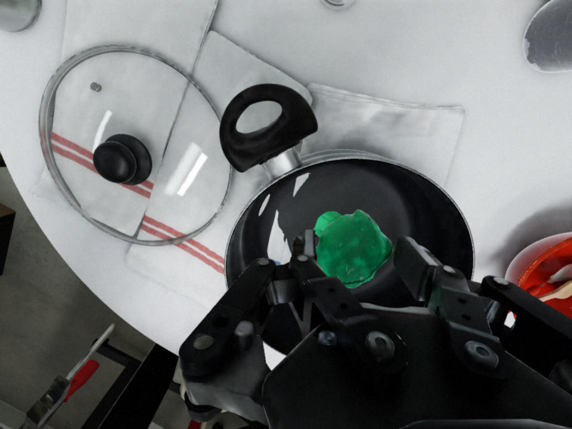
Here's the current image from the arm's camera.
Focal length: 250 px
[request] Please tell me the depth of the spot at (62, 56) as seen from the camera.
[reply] 28.6 centimetres from the camera.
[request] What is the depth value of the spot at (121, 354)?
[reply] Roughly 132.5 centimetres from the viewpoint.
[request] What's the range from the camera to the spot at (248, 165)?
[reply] 22.0 centimetres.
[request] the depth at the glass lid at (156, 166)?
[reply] Roughly 29.5 centimetres.
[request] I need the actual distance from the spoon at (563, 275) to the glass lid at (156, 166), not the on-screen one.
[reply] The distance is about 53.8 centimetres.
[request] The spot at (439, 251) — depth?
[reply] Somewhere near 28.8 centimetres.
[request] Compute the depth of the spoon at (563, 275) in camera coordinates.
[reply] 32.9 centimetres or so.
